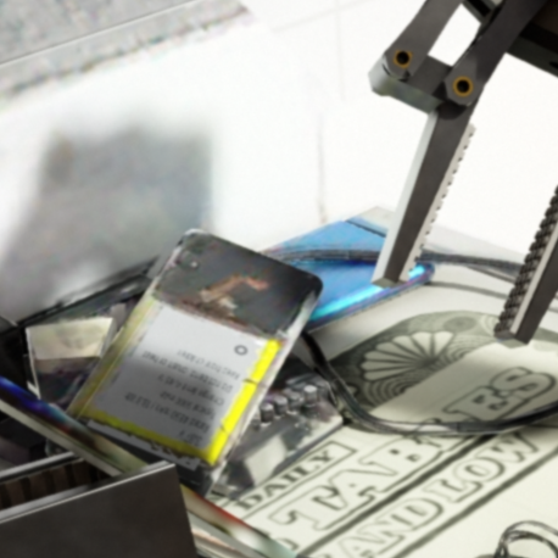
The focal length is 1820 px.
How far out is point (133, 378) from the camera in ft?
2.61

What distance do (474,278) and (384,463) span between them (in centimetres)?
18.8

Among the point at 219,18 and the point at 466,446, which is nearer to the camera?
the point at 466,446

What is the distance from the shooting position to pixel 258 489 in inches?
30.45

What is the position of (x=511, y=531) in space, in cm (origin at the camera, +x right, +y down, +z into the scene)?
(9.0, 9.8, 70.4)

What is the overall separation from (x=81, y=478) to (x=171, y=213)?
61.8cm

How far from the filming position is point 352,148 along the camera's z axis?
1016 millimetres

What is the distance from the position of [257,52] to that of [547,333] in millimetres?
211

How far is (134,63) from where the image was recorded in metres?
0.89

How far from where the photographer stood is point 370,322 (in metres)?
0.91

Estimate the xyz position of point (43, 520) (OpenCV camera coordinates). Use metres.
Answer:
(-0.037, 0.038, 0.283)

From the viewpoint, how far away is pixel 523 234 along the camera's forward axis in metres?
1.14

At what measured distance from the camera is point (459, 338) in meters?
0.89

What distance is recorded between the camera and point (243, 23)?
0.94 m

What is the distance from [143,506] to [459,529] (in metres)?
0.46

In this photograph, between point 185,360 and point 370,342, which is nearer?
point 185,360

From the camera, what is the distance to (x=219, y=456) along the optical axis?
77.2 cm

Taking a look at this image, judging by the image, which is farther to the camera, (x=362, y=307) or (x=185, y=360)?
(x=362, y=307)

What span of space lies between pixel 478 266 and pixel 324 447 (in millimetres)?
169

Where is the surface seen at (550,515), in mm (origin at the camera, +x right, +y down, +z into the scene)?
(111, 97, 741)

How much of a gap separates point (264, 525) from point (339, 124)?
31.9 centimetres
